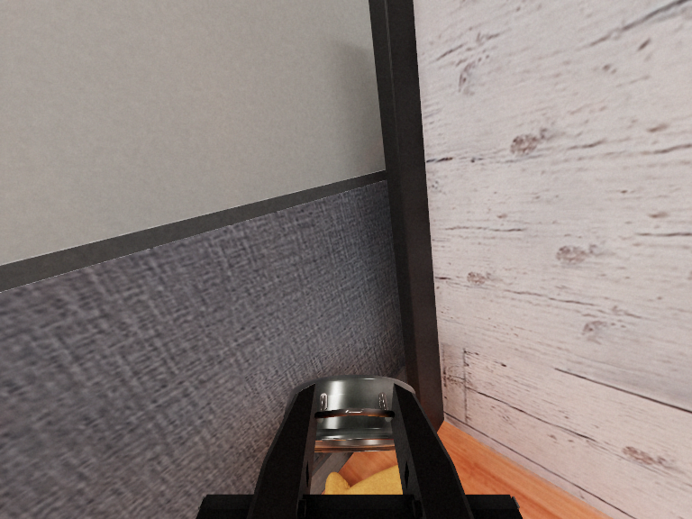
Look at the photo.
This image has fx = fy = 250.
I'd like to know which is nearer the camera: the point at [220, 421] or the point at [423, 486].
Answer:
The point at [423, 486]
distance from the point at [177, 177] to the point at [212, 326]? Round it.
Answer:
9 centimetres
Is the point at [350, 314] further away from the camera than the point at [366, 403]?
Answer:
Yep
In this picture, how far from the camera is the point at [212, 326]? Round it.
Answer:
16 centimetres
